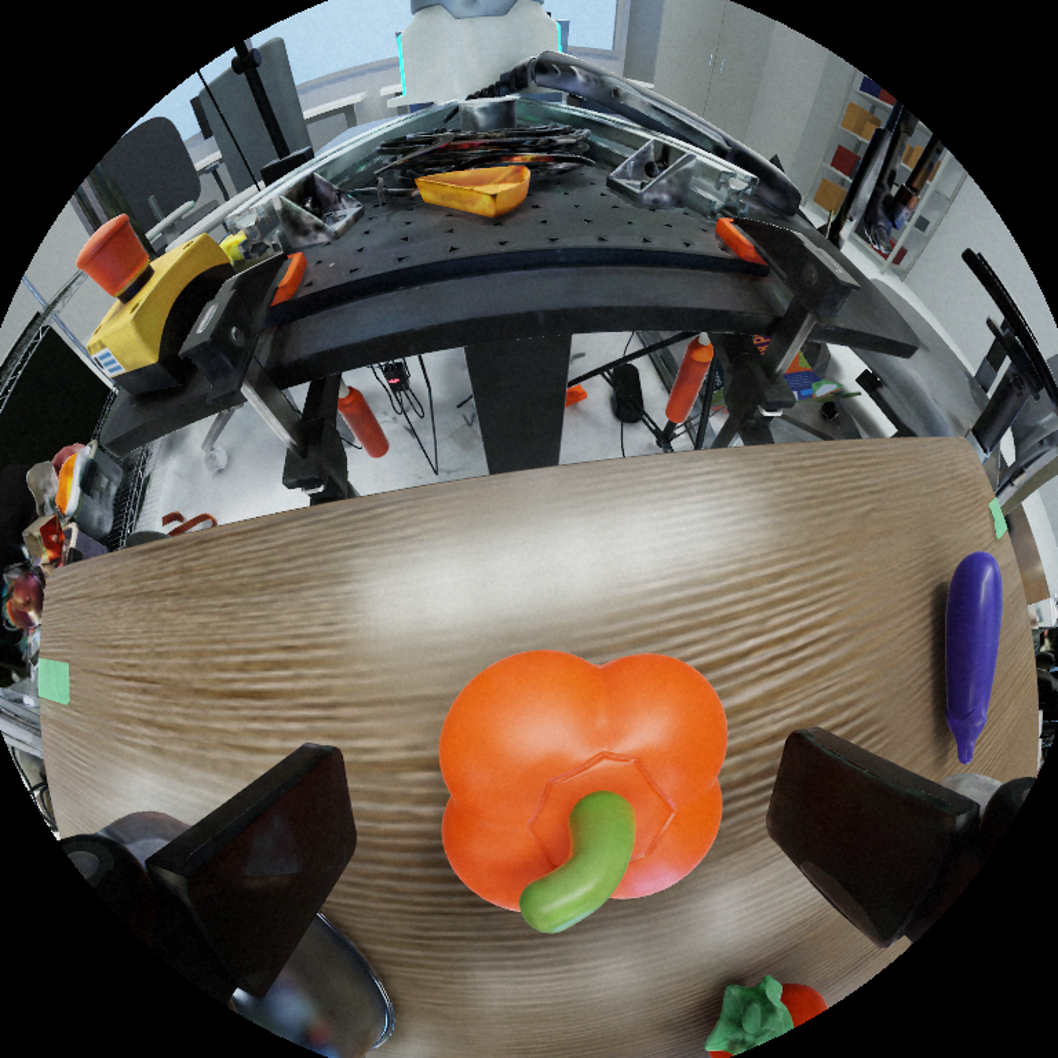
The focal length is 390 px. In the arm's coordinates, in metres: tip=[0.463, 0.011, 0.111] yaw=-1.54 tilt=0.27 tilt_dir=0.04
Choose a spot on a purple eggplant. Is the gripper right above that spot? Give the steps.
Purple eggplant: pixel (959, 621)
Going straight down, the gripper lands at: (557, 750)
Offset right in the picture ≈ 0.165 m
Offset up in the picture ≈ 0.017 m
Picture right, in the arm's axes = (cos(yaw), sin(yaw)) = (cos(-1.54), sin(-1.54)) = (0.031, -1.000)
Picture up, in the arm's axes = (-sin(yaw), cos(yaw)) = (1.000, 0.031)
Move = offset right · picture right + offset up · picture up = 0.165 · (0.031, -1.000) + 0.017 · (1.000, 0.031) = (0.022, -0.164) m
Target = tip + move = (0.463, 0.011) + (0.022, -0.164) = (0.485, -0.153) m
Distance to move = √(0.022² + (-0.164)²) = 0.165 m
Lined up (within 0.02 m)? 0.165 ≥ 0.02, so no
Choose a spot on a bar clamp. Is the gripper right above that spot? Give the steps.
Bar clamp: pixel (222, 361)
Going straight down, the gripper lands at: (557, 750)
Offset right in the picture ≈ -0.121 m
Offset up in the picture ≈ 0.117 m
Picture right, in the arm's axes = (cos(yaw), sin(yaw)) = (cos(-1.54), sin(-1.54)) = (0.031, -1.000)
Picture up, in the arm's axes = (-sin(yaw), cos(yaw)) = (1.000, 0.031)
Move = offset right · picture right + offset up · picture up = -0.121 · (0.031, -1.000) + 0.117 · (1.000, 0.031) = (0.113, 0.125) m
Target = tip + move = (0.463, 0.011) + (0.113, 0.125) = (0.576, 0.136) m
Distance to move = √(0.113² + 0.125²) = 0.169 m
Lined up (within 0.02 m)? 0.169 ≥ 0.02, so no
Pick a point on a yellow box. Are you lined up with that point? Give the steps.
Yellow box: pixel (189, 274)
Going straight down, the gripper lands at: (557, 750)
Offset right in the picture ≈ -0.190 m
Offset up in the picture ≈ 0.191 m
Picture right, in the arm's axes = (cos(yaw), sin(yaw)) = (cos(-1.54), sin(-1.54)) = (0.031, -1.000)
Picture up, in the arm's axes = (-sin(yaw), cos(yaw)) = (1.000, 0.031)
Move = offset right · picture right + offset up · picture up = -0.190 · (0.031, -1.000) + 0.191 · (1.000, 0.031) = (0.185, 0.196) m
Target = tip + move = (0.463, 0.011) + (0.185, 0.196) = (0.648, 0.207) m
Distance to move = √(0.185² + 0.196²) = 0.270 m
Lined up (within 0.02 m)? 0.270 ≥ 0.02, so no
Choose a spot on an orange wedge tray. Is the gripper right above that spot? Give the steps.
Orange wedge tray: pixel (475, 188)
Going straight down, the gripper lands at: (557, 750)
Offset right in the picture ≈ -0.041 m
Offset up in the picture ≈ 0.287 m
Picture right, in the arm's axes = (cos(yaw), sin(yaw)) = (cos(-1.54), sin(-1.54)) = (0.031, -1.000)
Picture up, in the arm's axes = (-sin(yaw), cos(yaw)) = (1.000, 0.031)
Move = offset right · picture right + offset up · picture up = -0.041 · (0.031, -1.000) + 0.287 · (1.000, 0.031) = (0.286, 0.050) m
Target = tip + move = (0.463, 0.011) + (0.286, 0.050) = (0.749, 0.061) m
Distance to move = √(0.286² + 0.050²) = 0.290 m
Lined up (within 0.02 m)? 0.290 ≥ 0.02, so no
